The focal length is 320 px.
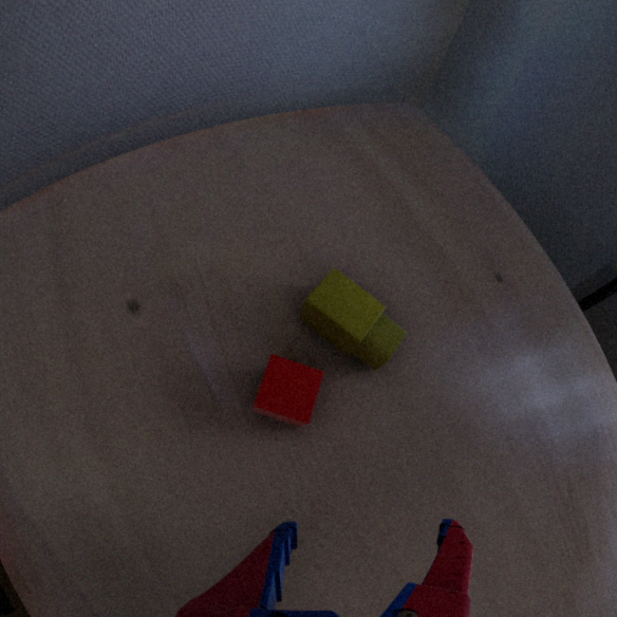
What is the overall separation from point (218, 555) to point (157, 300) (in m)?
0.170

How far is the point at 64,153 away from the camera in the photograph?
0.253 meters

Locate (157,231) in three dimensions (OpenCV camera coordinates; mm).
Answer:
(-117, -59, 228)

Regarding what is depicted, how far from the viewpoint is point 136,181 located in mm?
245

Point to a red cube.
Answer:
(287, 390)

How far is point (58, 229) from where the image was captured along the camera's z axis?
0.701ft

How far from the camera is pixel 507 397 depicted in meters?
0.219

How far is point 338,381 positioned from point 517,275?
0.216 metres

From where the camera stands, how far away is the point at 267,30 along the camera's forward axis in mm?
255

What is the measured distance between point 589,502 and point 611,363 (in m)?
0.308

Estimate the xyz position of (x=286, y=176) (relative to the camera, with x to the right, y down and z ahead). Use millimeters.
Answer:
(-19, -117, 271)

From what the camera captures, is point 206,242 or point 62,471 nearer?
point 62,471

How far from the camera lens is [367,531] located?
167 mm

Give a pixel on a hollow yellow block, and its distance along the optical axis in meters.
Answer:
(338, 295), 0.194 meters

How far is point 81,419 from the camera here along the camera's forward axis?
0.164 m

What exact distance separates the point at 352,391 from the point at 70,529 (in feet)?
0.698

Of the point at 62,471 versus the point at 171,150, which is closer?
the point at 62,471

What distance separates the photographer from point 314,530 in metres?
0.163

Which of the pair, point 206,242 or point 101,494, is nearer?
point 101,494
